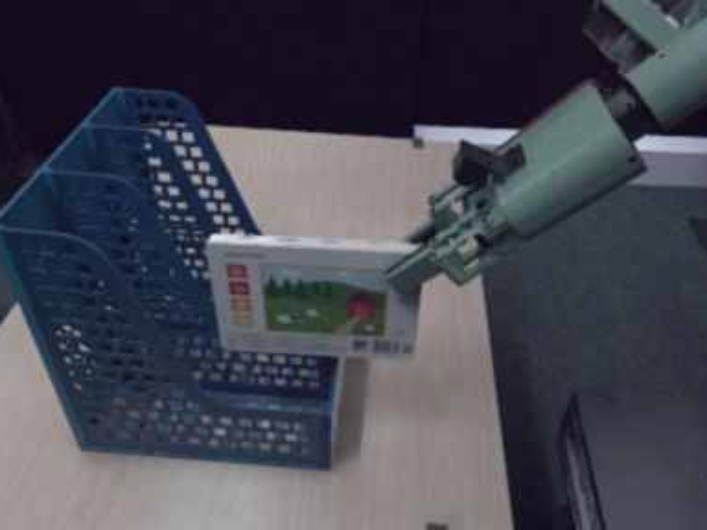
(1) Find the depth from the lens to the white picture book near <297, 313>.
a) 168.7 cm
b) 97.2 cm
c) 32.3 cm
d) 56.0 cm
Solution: d) 56.0 cm
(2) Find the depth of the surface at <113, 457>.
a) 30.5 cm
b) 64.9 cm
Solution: b) 64.9 cm
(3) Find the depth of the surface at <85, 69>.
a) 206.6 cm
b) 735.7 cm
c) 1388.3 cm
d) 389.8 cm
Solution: a) 206.6 cm
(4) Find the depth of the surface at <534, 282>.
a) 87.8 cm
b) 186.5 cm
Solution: b) 186.5 cm
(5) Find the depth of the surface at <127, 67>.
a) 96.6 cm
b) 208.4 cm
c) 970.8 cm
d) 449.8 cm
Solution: b) 208.4 cm
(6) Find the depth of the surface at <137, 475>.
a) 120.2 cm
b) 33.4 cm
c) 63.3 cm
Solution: c) 63.3 cm
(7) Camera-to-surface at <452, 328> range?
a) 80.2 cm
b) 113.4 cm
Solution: a) 80.2 cm
